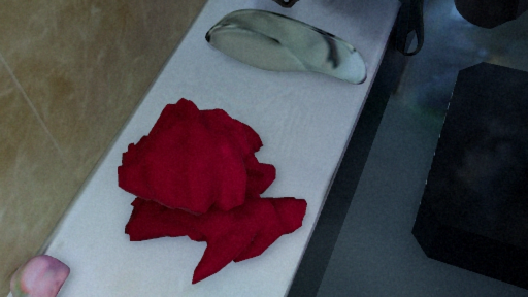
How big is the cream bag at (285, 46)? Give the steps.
True size: about 30.6 cm
Opposite edges: (215, 23), (366, 73)
Size in pixels = sqrt((366 - 215)^2 + (73 - 23)^2) = 159 px
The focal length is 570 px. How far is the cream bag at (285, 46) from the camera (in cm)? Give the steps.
Distance from the camera = focal length * true size / size in pixels = 570 * 30.6 / 159 = 109.7 cm
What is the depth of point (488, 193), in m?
1.528
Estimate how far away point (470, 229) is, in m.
1.471
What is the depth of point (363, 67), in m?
1.114
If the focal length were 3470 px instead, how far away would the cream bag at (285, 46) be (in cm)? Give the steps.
Distance from the camera = focal length * true size / size in pixels = 3470 * 30.6 / 159 = 667.8 cm
